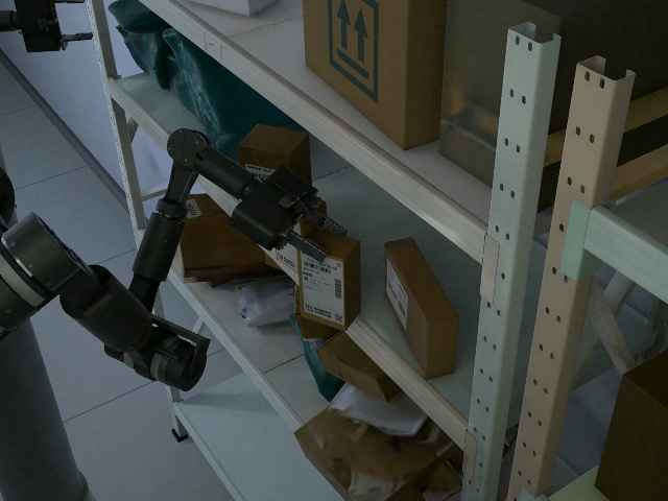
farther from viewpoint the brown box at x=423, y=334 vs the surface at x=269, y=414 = the surface at x=269, y=414
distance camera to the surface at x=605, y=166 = 3 ft
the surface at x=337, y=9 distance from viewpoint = 4 ft
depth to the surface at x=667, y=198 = 3 ft
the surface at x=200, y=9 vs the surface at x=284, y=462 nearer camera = the surface at x=200, y=9
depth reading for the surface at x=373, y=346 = 5 ft
